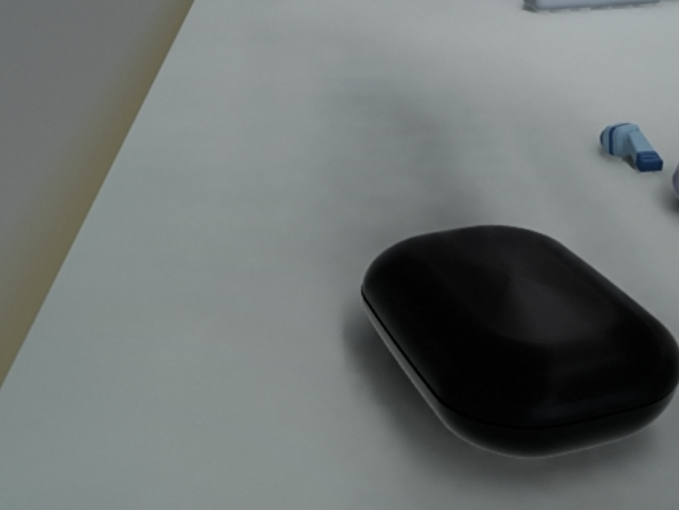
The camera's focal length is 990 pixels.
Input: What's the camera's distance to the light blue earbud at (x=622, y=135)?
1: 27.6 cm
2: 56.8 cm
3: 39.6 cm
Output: 3
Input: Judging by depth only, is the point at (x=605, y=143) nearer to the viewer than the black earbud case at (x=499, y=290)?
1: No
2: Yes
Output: 1
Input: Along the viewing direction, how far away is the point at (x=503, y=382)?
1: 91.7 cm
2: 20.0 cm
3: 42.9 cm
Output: 2
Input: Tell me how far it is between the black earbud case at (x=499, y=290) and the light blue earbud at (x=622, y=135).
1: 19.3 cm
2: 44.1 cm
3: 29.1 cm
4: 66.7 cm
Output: 1
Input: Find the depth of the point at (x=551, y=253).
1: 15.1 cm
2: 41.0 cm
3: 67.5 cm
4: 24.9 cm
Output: 4
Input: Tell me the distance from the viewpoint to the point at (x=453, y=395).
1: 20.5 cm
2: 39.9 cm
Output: 1
